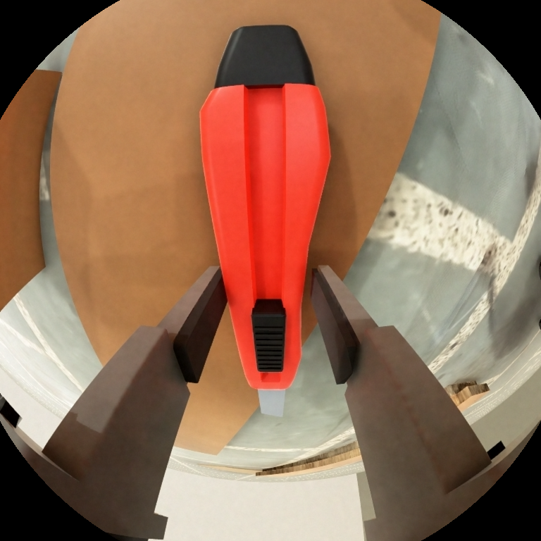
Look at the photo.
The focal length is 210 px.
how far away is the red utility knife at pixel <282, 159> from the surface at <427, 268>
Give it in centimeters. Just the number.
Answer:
14.3
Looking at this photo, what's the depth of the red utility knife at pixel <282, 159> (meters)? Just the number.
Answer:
0.053
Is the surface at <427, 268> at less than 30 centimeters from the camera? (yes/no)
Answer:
yes
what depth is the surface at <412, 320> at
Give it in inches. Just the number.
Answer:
6.4
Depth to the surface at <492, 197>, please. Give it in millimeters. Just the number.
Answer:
97
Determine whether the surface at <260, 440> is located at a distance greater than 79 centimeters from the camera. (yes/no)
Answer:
no
